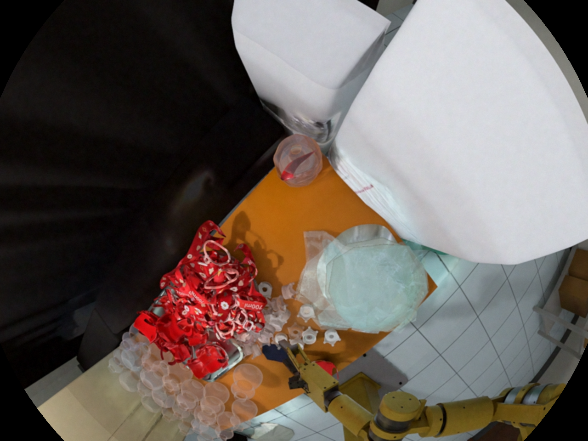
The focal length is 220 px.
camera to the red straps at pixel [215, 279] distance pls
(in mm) Around 490mm.
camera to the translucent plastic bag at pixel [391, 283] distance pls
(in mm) Around 510mm.
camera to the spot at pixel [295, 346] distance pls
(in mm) Around 475mm.
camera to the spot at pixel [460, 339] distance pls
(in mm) Around 866mm.
